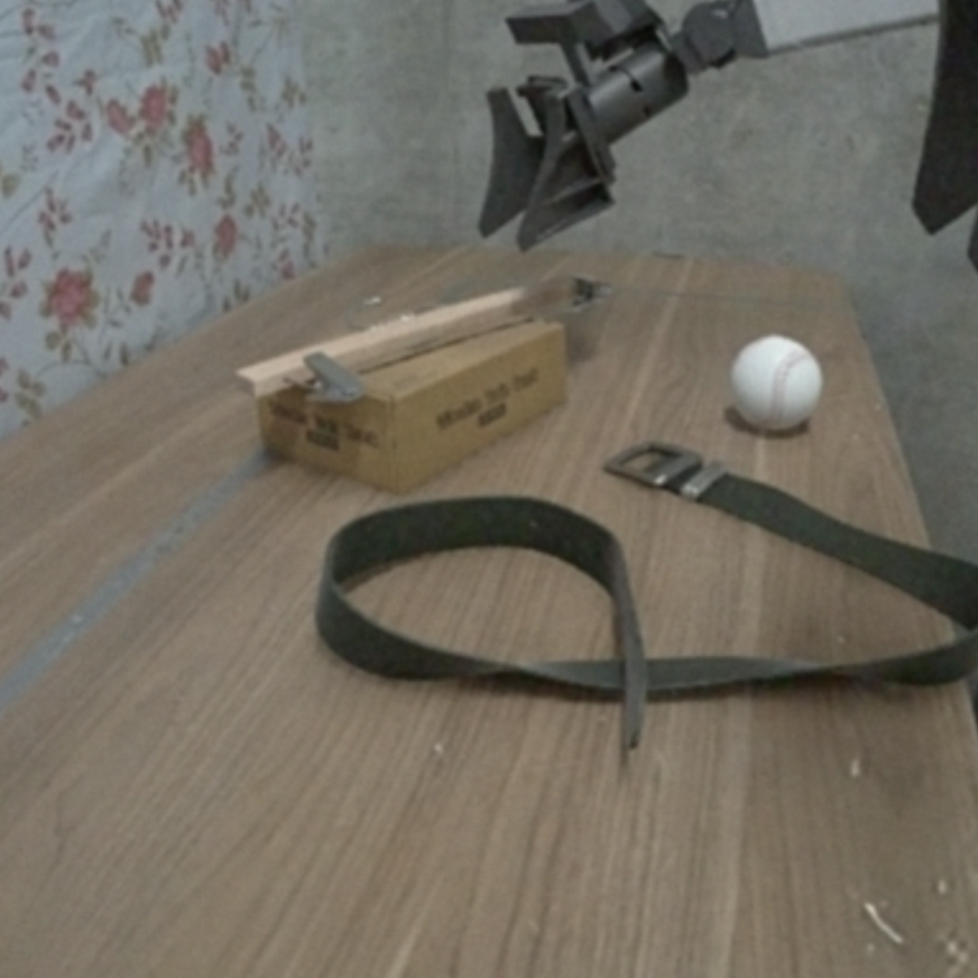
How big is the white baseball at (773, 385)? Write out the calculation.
True span ≈ 6.8 cm
Endpoints: (743, 416), (806, 352)
Span in the image = √((806 − 743)² + (416 − 352)²) = 90 px
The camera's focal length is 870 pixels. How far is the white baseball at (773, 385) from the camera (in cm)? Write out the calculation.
Distance = focal length × true span / span in the image = 870 × 6.8 / 90 = 65.7 cm
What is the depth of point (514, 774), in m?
0.343
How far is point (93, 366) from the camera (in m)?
0.777
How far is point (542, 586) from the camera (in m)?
0.470
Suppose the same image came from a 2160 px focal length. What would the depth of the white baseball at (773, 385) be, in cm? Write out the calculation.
Distance = focal length × true span / span in the image = 2160 × 6.8 / 90 = 163.2 cm
